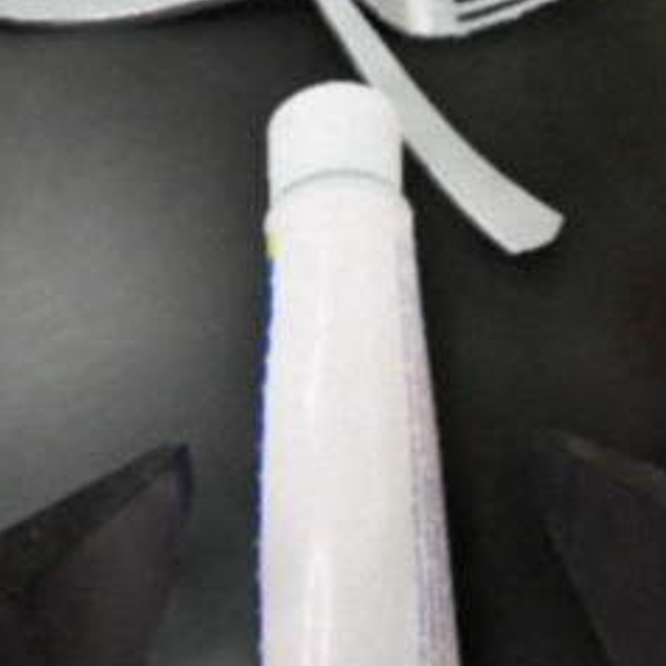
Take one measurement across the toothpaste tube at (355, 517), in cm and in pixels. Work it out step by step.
Real span: about 3.4 cm
Endpoints: (256, 523), (443, 512)
Span in the image = sqrt((443 - 256)^2 + (523 - 512)^2) = 187 px
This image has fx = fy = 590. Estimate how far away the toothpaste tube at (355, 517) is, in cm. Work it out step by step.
Distance from the camera = focal length * real span / span in the image = 590 * 3.4 / 187 = 10.7 cm
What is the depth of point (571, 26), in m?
0.169
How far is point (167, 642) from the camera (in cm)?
12.5
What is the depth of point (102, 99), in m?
0.162
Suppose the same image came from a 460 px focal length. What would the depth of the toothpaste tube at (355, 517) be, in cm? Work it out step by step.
Distance from the camera = focal length * real span / span in the image = 460 * 3.4 / 187 = 8.4 cm
